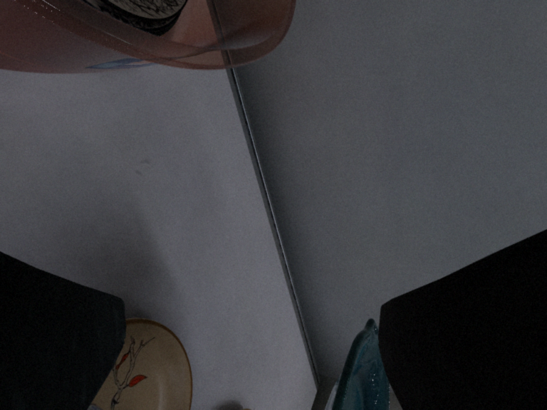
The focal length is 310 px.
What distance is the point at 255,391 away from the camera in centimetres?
56.7

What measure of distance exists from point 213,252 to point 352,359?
1.047ft

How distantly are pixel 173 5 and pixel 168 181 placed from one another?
0.20 metres

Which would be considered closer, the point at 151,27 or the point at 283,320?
the point at 151,27

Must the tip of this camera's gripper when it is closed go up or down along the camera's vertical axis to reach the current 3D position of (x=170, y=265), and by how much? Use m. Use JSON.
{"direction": "down", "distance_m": 0.054}

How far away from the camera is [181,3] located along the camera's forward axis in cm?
35.4

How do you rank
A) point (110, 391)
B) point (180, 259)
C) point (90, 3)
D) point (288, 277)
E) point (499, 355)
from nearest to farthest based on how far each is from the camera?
point (499, 355) < point (90, 3) < point (110, 391) < point (180, 259) < point (288, 277)

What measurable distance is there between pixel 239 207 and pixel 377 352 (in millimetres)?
326

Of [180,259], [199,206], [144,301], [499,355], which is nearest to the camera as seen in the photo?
[499,355]

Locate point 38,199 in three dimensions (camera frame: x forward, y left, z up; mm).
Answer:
(265, 199, 5)

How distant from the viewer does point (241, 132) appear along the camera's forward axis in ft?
1.76

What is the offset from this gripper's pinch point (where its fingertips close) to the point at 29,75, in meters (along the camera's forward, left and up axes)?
(0.182, 0.198, 0.131)

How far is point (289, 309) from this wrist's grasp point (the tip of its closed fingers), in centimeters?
65.7

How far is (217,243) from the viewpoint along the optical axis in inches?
18.77

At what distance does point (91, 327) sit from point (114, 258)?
28.9cm

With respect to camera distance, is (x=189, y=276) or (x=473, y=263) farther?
(x=189, y=276)

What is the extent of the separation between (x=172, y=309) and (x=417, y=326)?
38.7cm

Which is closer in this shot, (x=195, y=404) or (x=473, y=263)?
(x=473, y=263)

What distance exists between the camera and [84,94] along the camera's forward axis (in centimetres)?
30.0

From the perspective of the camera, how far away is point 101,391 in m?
0.30

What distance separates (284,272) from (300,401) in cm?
31.9

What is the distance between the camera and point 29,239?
0.849ft

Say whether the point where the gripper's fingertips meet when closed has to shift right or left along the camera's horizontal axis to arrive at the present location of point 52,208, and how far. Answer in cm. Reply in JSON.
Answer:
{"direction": "left", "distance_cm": 18.9}

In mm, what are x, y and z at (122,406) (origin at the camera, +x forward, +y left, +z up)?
(319, 155, -206)

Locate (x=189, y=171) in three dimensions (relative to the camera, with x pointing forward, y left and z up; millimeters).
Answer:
(425, 115, 46)

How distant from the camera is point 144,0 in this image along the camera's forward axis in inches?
12.42

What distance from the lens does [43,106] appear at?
269mm
